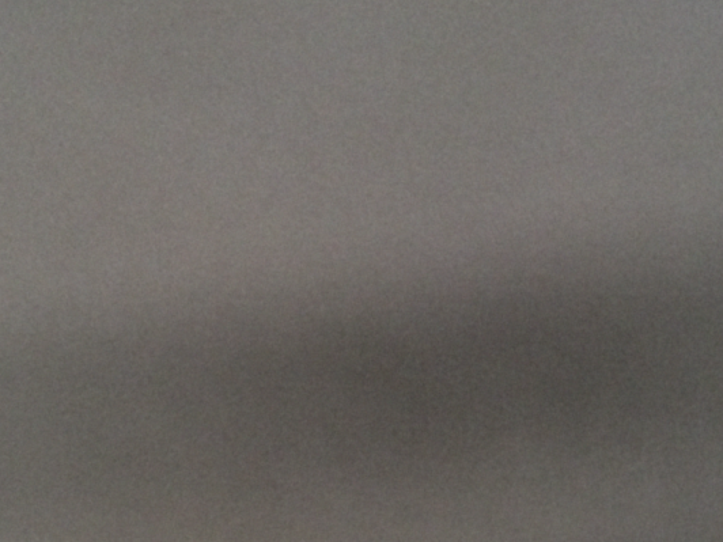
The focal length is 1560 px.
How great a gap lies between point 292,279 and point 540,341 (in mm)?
39

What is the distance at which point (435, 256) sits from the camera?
0.24m

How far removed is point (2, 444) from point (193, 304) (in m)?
0.04

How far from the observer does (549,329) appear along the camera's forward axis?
0.795ft

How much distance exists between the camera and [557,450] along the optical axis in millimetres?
245

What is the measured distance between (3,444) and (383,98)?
81mm

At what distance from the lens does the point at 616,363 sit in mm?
243

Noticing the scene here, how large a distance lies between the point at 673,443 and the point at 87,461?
3.61 inches

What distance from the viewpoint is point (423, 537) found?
247 mm

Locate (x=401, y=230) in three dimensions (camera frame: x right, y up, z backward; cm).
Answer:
(0.6, 0.6, -24.0)

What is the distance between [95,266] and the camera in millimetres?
240

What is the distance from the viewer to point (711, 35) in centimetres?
23.6

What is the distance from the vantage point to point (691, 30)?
0.24 m

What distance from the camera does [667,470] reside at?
9.68 inches

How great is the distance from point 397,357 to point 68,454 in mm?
54

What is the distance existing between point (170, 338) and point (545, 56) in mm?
72

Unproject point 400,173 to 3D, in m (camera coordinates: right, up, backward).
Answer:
(0.006, 0.015, -0.238)

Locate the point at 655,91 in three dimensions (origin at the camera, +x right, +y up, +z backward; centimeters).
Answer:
(4.4, 2.7, -23.7)
